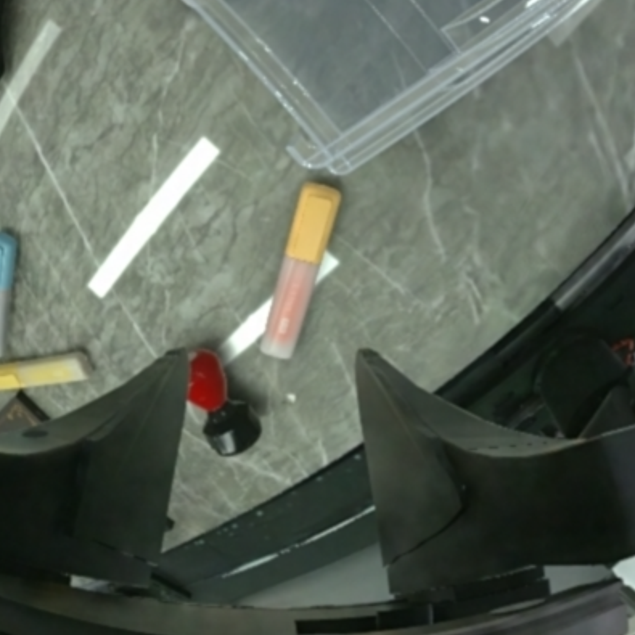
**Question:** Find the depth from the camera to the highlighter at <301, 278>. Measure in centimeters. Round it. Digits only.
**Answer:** 26

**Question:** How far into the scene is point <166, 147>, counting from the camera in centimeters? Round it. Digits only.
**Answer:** 24

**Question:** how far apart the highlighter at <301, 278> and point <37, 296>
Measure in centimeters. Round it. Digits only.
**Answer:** 21

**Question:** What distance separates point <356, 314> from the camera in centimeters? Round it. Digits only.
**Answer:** 29

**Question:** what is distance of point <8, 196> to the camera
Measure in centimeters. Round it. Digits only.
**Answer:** 25

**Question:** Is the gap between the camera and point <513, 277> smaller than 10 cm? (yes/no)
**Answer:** no

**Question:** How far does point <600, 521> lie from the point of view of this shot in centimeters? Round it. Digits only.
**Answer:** 3

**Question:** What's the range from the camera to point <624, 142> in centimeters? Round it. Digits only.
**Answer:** 23

